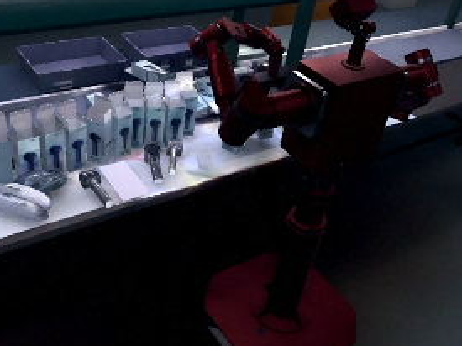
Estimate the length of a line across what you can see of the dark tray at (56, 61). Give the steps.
Real size ≈ 45.0 cm
Edges: (23, 70), (123, 57)
Size in the image = √((123 - 23)² + (70 - 57)²) = 101 px
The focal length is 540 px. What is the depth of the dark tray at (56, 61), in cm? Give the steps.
Depth = focal length · real size / size in the image = 540 · 45.0 / 101 = 240.6 cm
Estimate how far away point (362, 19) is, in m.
1.55
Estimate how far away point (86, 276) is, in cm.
253.1
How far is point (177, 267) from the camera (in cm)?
264.9
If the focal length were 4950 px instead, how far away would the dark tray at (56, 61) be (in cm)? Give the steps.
Depth = focal length · real size / size in the image = 4950 · 45.0 / 101 = 2205.4 cm
